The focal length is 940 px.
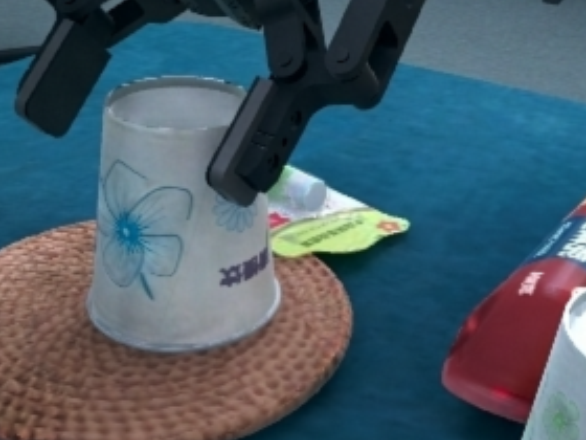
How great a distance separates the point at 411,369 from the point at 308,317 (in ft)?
0.147

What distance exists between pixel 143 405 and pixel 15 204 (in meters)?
0.177

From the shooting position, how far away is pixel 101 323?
353 mm

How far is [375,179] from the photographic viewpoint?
499mm

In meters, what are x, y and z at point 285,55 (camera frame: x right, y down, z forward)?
(-0.002, -0.052, 0.295)

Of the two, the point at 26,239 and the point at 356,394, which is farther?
the point at 26,239

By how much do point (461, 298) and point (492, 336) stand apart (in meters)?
0.085

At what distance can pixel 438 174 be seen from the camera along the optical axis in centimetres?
50.7

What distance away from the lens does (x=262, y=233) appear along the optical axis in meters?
0.348

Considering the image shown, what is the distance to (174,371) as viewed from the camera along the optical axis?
0.333 m

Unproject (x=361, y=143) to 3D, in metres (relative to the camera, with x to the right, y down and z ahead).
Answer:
(0.040, -0.044, 0.541)

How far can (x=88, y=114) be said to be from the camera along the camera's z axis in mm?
562

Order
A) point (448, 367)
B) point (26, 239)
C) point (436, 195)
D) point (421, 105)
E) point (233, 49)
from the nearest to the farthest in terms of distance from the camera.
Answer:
point (448, 367) → point (26, 239) → point (436, 195) → point (421, 105) → point (233, 49)

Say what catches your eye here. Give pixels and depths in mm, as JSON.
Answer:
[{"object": "brown woven coaster", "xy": [28, 294], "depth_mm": 376}]

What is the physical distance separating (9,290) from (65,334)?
0.041 metres

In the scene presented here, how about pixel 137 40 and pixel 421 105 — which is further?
pixel 137 40

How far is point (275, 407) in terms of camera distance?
0.319 meters

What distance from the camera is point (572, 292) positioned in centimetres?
30.5
